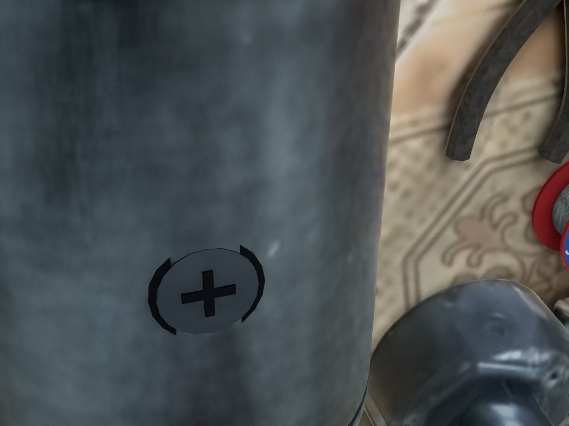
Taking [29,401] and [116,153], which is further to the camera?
[29,401]

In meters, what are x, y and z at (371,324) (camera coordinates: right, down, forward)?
(0.017, 0.021, 0.158)

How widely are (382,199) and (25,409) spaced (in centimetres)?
6.9

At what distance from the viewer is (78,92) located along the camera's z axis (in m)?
0.10

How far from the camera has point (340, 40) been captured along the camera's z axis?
10.9cm

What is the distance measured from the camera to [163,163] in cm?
10.4

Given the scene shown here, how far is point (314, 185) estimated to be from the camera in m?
0.12

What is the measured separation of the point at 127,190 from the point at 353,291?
4.9 centimetres

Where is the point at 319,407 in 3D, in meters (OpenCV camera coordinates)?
(0.006, 0.034, 0.144)

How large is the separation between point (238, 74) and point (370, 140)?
0.03 metres

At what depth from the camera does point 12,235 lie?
0.11m

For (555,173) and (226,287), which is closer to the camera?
(226,287)

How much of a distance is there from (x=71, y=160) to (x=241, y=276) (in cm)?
3.0

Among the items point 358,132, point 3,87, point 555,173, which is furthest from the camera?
point 555,173

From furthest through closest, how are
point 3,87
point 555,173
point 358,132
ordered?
point 555,173 > point 358,132 > point 3,87

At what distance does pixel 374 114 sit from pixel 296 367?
43mm

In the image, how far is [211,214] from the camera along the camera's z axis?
11.0 centimetres

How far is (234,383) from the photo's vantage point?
0.13 m

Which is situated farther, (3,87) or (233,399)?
(233,399)

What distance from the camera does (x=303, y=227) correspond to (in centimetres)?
12.0

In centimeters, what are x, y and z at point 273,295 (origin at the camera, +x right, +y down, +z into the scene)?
(-0.2, 1.2, 12.2)

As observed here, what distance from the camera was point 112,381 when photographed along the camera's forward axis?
0.12 m

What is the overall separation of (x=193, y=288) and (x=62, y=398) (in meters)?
0.03
